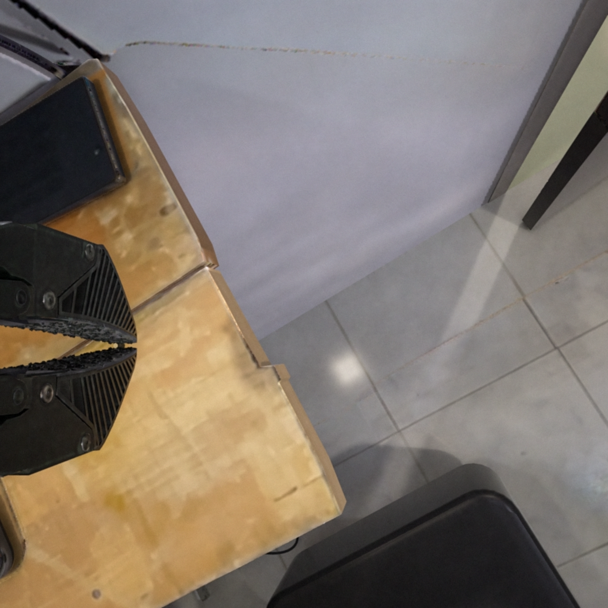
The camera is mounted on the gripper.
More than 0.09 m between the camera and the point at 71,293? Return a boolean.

True

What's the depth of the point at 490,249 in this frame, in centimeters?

130.5 cm

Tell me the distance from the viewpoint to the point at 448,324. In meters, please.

1.311 m

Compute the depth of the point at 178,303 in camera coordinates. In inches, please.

10.2 in

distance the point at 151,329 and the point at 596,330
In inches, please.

49.7 in

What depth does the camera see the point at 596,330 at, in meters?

1.234 m

